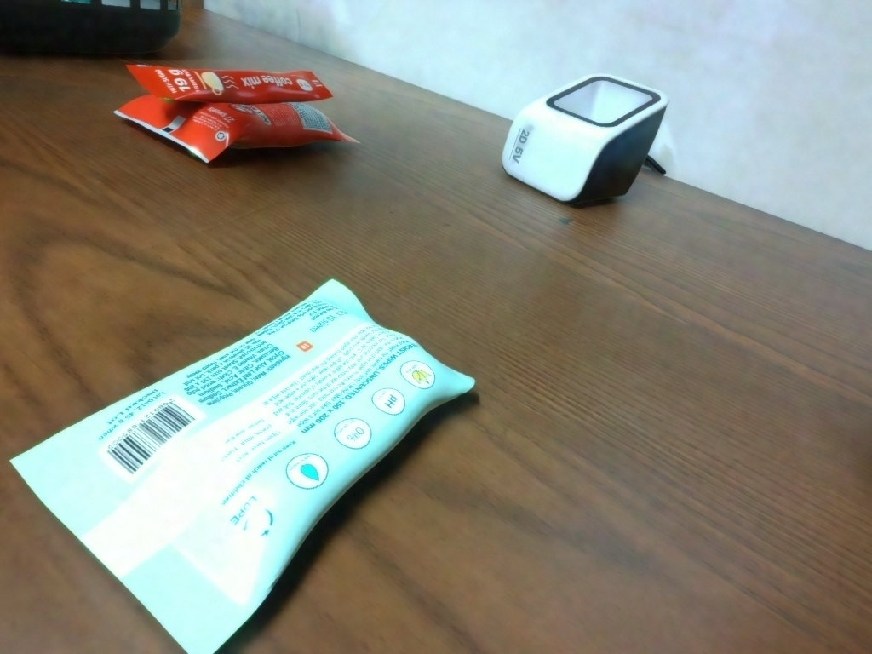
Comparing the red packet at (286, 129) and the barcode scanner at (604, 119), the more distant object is the barcode scanner.
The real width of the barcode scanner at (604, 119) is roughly 116mm.
